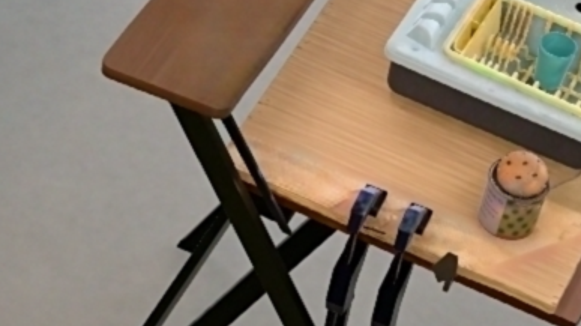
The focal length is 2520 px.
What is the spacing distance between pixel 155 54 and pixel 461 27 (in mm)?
346

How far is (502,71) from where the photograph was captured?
2728 mm

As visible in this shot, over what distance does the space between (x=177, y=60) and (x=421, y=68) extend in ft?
0.873

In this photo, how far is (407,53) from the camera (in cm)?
267.4

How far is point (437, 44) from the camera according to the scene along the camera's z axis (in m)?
2.693

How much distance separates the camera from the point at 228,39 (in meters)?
2.624

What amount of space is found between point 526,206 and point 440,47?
0.216m

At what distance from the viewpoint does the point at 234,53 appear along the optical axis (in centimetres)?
261.1

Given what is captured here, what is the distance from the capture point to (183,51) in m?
2.599

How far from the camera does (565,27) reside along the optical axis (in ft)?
9.022

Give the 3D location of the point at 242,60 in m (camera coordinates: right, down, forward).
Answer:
(-0.050, -0.105, 2.605)

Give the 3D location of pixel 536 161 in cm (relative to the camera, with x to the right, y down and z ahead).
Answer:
(25.2, -0.2, 258.4)

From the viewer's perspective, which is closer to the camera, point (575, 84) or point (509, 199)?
point (509, 199)

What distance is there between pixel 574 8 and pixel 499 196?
37.1 centimetres

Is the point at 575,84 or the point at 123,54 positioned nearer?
the point at 123,54

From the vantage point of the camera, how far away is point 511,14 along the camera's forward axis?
2.768 m
